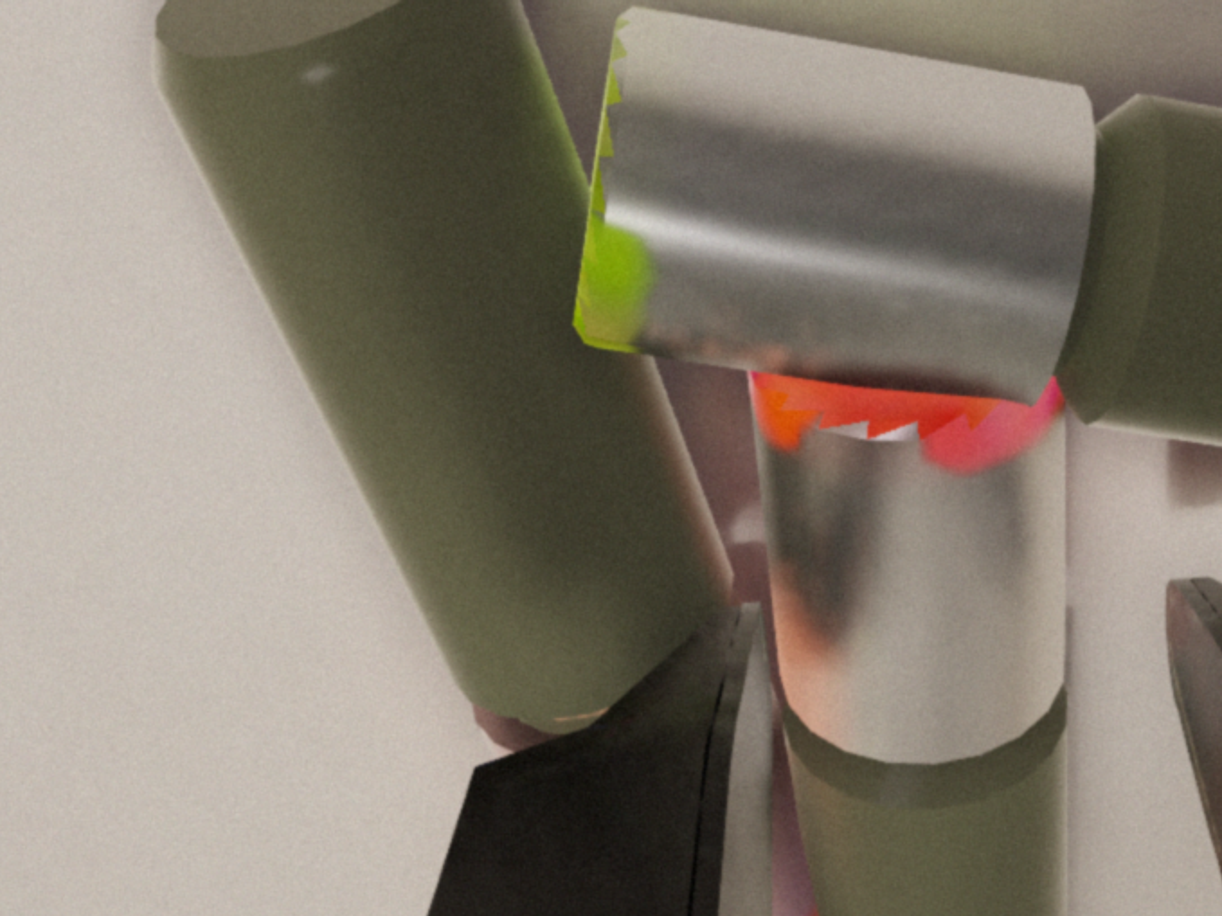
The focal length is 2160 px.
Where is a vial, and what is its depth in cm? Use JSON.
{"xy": [970, 702], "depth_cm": 13.8}
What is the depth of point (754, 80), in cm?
11.7
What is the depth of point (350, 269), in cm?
11.5
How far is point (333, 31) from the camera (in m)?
0.109
